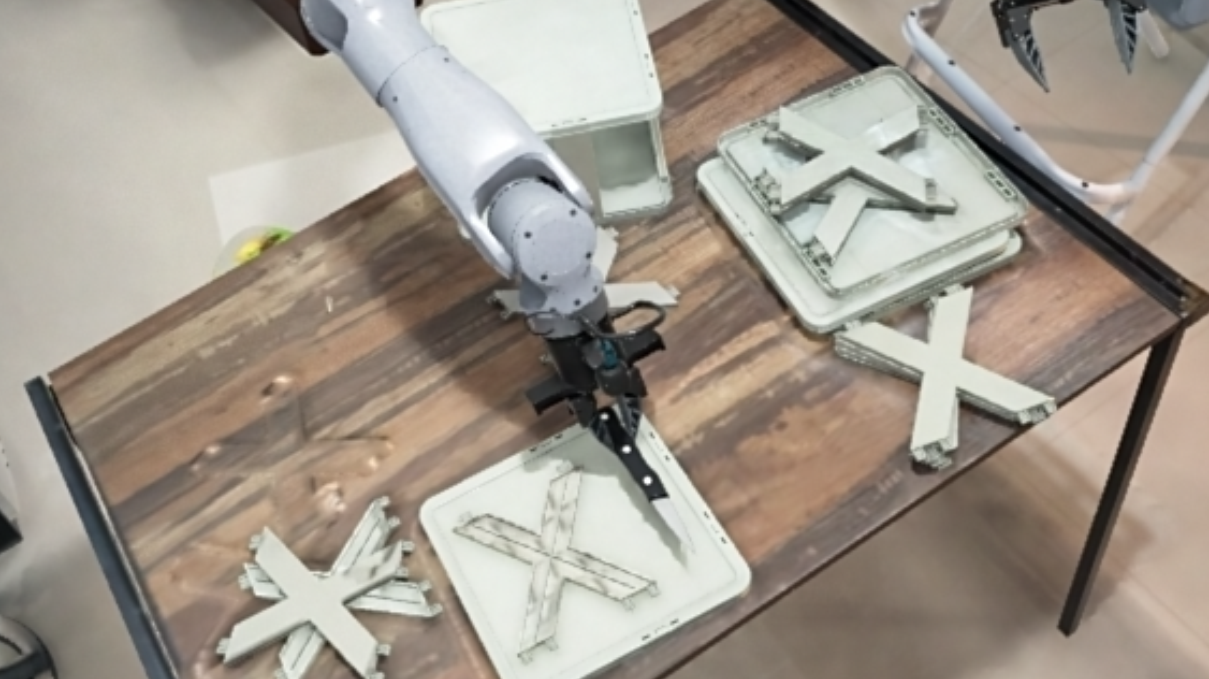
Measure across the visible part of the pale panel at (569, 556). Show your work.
Actual span ≈ 25.4 cm
Edge pixels: (467, 612), (694, 489)
Apparent span = sqrt((694 - 467)^2 + (612 - 489)^2) = 258 px
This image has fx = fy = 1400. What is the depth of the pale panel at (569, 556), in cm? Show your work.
Distance = focal length * actual span / apparent span = 1400 * 25.4 / 258 = 137.8 cm
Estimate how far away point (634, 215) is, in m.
1.638
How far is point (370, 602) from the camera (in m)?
1.385
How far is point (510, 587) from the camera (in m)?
1.359
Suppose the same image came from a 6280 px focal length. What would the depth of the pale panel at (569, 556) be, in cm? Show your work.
Distance = focal length * actual span / apparent span = 6280 * 25.4 / 258 = 618.3 cm
